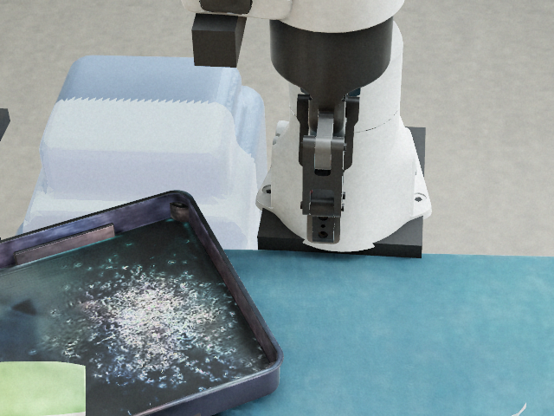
Say which is nearer to the lens: point x=412, y=401 or point x=43, y=393.
Point x=43, y=393.
What's the straight distance from point x=232, y=305 over to point x=412, y=401, in mm?
205 mm.
How long would a straight line from point x=43, y=393 to point x=471, y=294 be, in mm?
473 mm.
